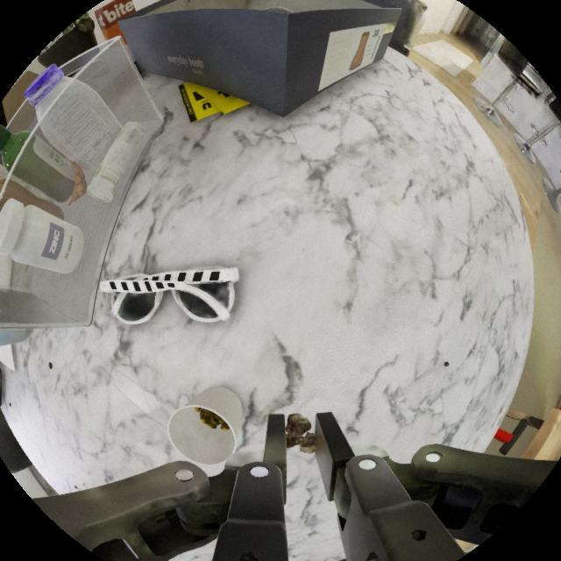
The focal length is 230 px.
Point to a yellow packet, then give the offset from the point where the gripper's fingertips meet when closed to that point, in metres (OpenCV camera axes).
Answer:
(191, 91), offset (-0.123, -0.310, 0.120)

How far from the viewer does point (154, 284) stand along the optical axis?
15.0 cm

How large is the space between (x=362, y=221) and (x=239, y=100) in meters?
0.192

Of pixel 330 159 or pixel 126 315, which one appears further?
pixel 330 159

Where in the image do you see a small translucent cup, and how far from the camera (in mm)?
(215,433), 148 mm

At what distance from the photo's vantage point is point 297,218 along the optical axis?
18.3 centimetres

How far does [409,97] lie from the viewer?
0.696ft

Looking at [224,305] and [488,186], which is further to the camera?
[488,186]

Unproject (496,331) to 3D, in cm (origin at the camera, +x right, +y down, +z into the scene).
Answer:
(24.1, 5.7, 16.9)

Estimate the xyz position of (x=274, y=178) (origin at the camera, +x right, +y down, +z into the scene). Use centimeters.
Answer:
(-0.5, -9.0, 18.8)

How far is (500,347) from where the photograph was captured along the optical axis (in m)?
0.166

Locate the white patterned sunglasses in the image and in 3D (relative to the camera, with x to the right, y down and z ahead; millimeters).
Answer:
[203,303], at (-59, 18, 168)

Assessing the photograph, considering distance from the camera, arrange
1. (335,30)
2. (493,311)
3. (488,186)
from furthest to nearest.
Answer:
(488,186), (493,311), (335,30)

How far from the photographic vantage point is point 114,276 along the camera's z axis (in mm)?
175

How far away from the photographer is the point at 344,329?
0.171 metres

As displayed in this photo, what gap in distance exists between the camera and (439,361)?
166 mm

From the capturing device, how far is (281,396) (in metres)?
0.163

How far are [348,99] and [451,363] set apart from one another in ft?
1.021

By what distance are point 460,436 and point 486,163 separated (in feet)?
1.173

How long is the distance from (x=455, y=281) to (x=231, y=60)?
0.305 meters
